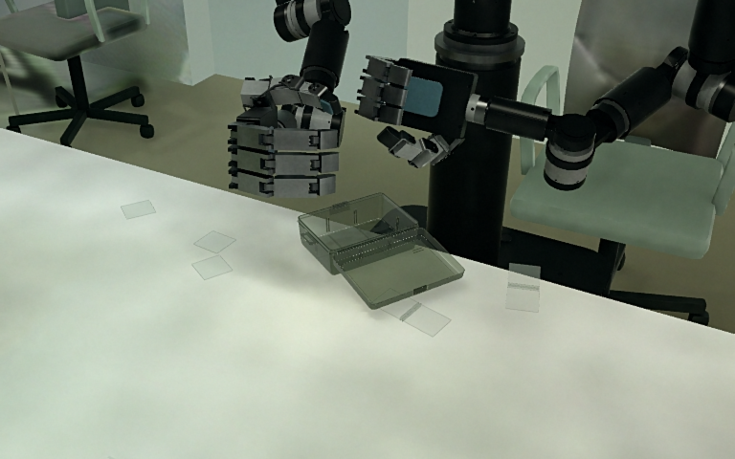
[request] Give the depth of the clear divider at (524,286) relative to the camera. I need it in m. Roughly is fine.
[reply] 1.2
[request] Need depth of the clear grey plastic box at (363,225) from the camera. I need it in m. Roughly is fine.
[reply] 1.4
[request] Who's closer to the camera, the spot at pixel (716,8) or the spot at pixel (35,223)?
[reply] spot at pixel (716,8)
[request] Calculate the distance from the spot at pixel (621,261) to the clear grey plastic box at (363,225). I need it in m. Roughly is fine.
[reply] 1.4
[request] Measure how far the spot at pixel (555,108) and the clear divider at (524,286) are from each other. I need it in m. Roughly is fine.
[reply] 1.2
